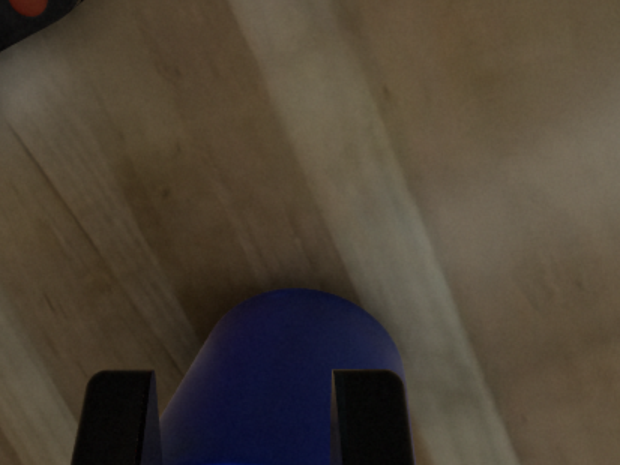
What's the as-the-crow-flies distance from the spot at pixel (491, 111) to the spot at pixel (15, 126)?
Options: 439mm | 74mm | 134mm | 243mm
134mm

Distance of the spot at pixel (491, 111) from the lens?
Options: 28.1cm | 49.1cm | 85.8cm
28.1cm

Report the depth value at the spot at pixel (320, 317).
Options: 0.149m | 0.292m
0.292m

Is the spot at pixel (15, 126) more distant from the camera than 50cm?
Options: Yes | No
No

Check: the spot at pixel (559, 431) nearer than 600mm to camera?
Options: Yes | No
Yes

